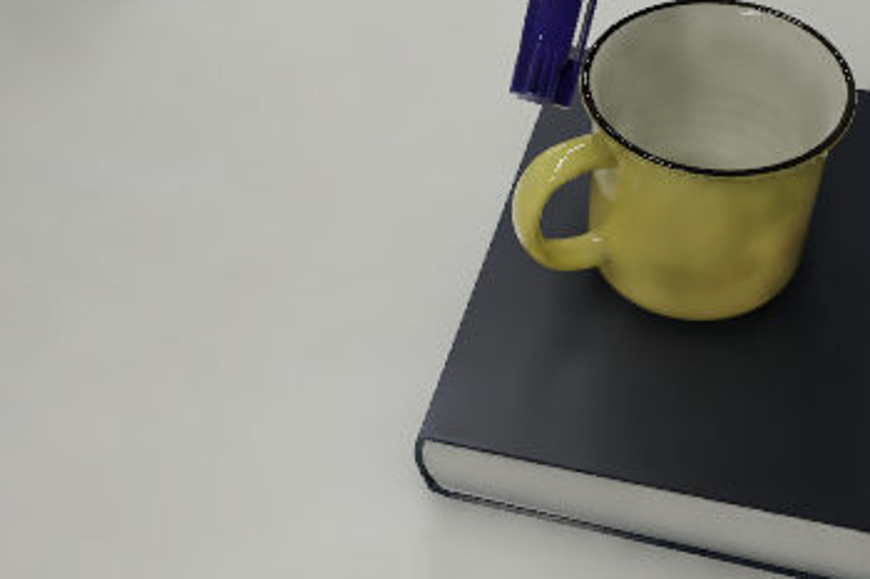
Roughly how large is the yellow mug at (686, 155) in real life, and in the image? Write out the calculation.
Physical span: about 12.0 cm
Opposite edges: (626, 298), (752, 2)
Span in pixels = sqrt((752 - 626)^2 + (298 - 2)^2) = 322 px
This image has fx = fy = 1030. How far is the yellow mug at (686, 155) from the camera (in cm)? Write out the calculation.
Depth = focal length * physical span / span in pixels = 1030 * 12.0 / 322 = 38.4 cm
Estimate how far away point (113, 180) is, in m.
0.522
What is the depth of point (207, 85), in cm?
56.3
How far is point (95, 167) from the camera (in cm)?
52.7
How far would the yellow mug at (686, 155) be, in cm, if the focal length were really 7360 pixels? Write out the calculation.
Depth = focal length * physical span / span in pixels = 7360 * 12.0 / 322 = 274.3 cm
